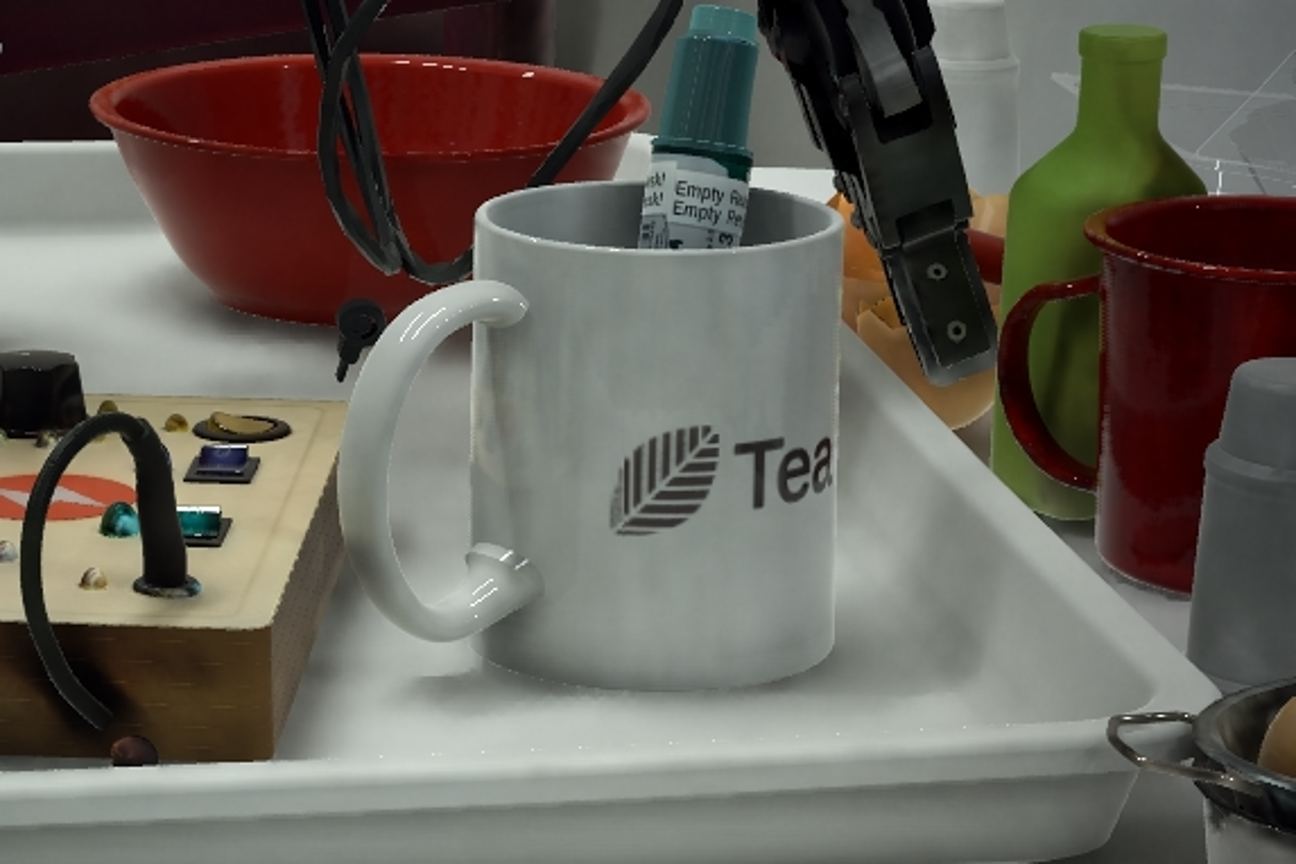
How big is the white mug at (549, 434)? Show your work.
True span ≈ 10.9 cm
Edges: (344, 429), (836, 441)
Apparent span = sqrt((836 - 344)^2 + (441 - 429)^2) = 492 px
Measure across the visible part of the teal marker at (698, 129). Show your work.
True span ≈ 2.0 cm
Edges: (660, 124), (748, 136)
Apparent span = sqrt((748 - 660)^2 + (136 - 124)^2) = 89 px
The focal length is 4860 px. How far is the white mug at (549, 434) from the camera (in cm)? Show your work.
Distance = focal length * true span / apparent span = 4860 * 10.9 / 492 = 107.7 cm
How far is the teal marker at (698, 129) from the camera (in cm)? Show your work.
Distance = focal length * true span / apparent span = 4860 * 2.0 / 89 = 109.2 cm
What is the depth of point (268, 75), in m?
1.478
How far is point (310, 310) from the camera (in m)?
1.380
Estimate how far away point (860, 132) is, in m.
1.191
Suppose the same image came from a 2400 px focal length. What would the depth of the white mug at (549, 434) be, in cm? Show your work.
Distance = focal length * true span / apparent span = 2400 * 10.9 / 492 = 53.2 cm
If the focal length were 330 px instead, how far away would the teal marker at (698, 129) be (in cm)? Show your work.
Distance = focal length * true span / apparent span = 330 * 2.0 / 89 = 7.4 cm
